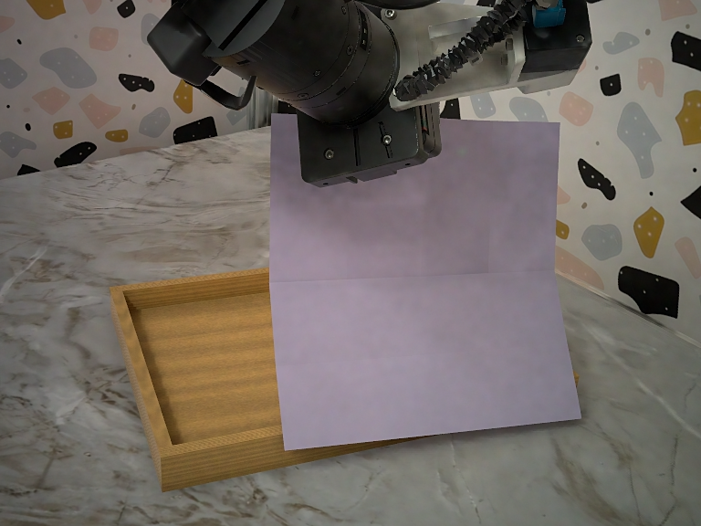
**Question:** How much greater is the camera distance to pixel [247, 239] than to pixel [369, 388]? Tell me briefly.
**Answer:** I'd say 24 centimetres.

**Question:** From where the camera sits, does pixel [562, 450] lie nearer than the wooden tray @ [181, 287]? Write 1 for yes and 0 for no.
**Answer:** 1

**Question:** Depth to pixel [291, 523], please. Tell me briefly.
**Answer:** It's roughly 48 centimetres from the lens.

**Question:** So how far away from us is pixel [599, 34] in this picture? Tell me briefly.
**Answer:** Somewhere near 71 centimetres.

**Question:** Depth estimate for pixel [256, 307], please. Tell me briefly.
**Answer:** About 65 centimetres from the camera.

**Question:** camera to pixel [122, 276] distance pls
Tell me briefly.
**Answer:** Somewhere near 70 centimetres.

